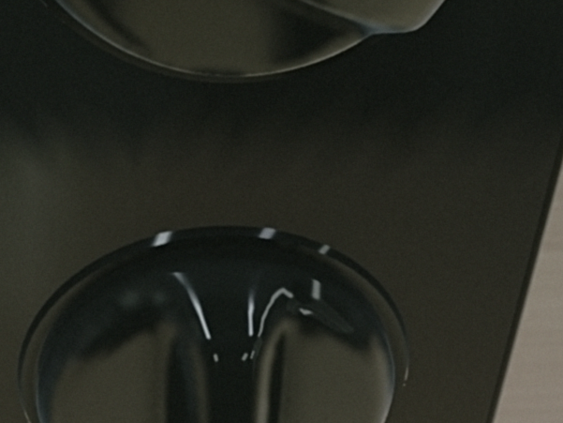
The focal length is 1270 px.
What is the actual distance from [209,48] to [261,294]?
27mm

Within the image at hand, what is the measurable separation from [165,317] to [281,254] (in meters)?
0.01

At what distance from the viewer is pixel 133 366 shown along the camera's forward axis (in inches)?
4.67

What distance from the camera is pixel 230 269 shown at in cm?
11.7

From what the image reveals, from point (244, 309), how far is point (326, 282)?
1.0 cm

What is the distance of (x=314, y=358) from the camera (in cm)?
12.1

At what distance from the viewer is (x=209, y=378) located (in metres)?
0.11

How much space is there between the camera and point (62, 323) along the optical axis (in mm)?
121

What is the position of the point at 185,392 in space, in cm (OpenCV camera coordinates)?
(-0.9, 1.6, 11.5)

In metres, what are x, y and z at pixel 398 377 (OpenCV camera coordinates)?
(0.012, 0.017, 0.132)

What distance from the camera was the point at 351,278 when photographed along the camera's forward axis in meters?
0.12

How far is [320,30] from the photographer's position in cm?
9.9

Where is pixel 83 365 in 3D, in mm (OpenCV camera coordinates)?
(-19, 14, 119)

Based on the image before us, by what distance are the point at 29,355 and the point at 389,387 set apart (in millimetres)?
36

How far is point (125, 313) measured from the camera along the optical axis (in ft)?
0.38

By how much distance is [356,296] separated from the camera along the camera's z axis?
123 mm
